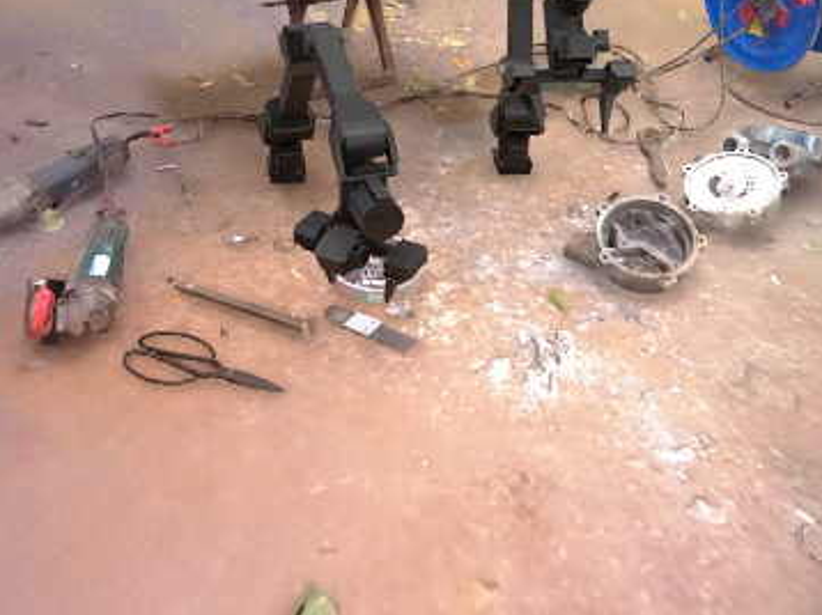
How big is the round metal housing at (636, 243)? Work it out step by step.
True span ≈ 17.7 cm
Edge pixels: (596, 211), (682, 279)
Apparent span = √((682 − 596)² + (279 − 211)²) = 110 px
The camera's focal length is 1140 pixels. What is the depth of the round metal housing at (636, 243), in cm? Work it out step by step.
Distance = focal length × true span ÷ apparent span = 1140 × 17.7 ÷ 110 = 183.4 cm
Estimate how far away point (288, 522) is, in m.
1.376
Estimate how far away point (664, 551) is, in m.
1.389
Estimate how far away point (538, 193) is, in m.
2.006
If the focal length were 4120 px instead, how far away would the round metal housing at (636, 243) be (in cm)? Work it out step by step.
Distance = focal length × true span ÷ apparent span = 4120 × 17.7 ÷ 110 = 662.9 cm
